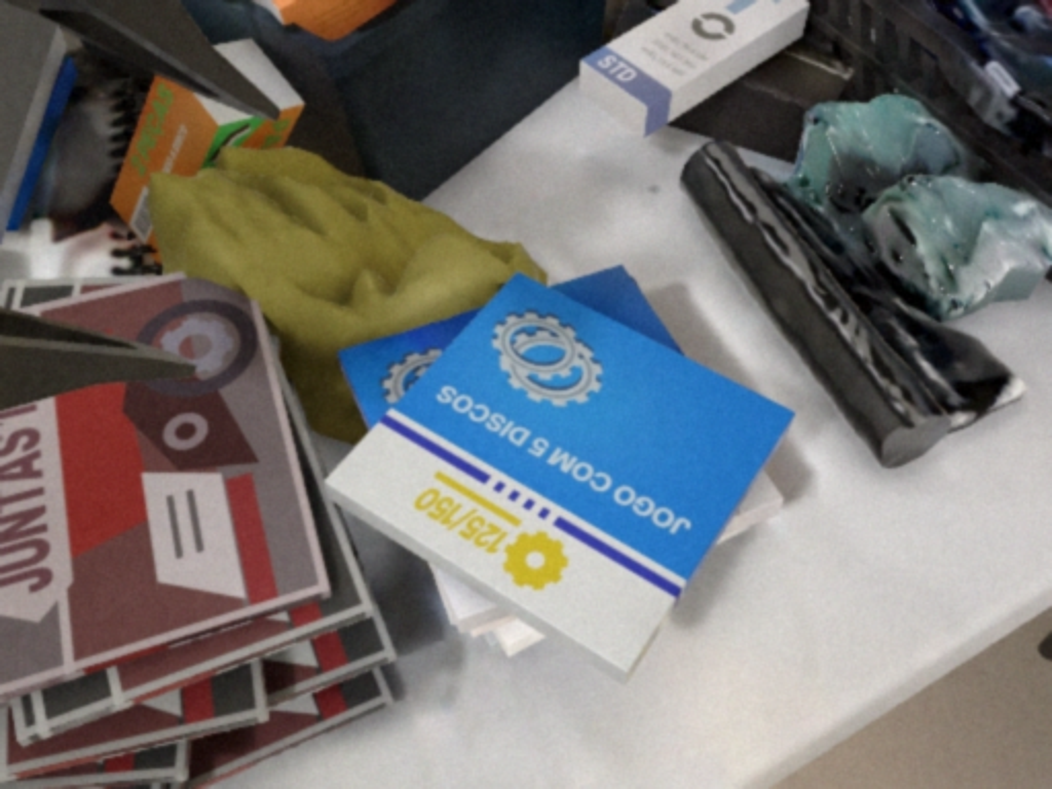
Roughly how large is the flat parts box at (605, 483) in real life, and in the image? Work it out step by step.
True span ≈ 12.8 cm
Edges: (426, 370), (711, 550)
Span in pixels = sqrt((711 - 426)^2 + (550 - 370)^2) = 337 px
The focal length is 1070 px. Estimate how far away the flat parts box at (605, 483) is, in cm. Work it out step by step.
Depth = focal length * true span / span in pixels = 1070 * 12.8 / 337 = 40.6 cm
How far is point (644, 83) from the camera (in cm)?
54.8
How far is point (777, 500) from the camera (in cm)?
39.6
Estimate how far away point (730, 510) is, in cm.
38.0
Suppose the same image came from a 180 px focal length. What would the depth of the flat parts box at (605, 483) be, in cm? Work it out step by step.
Depth = focal length * true span / span in pixels = 180 * 12.8 / 337 = 6.8 cm
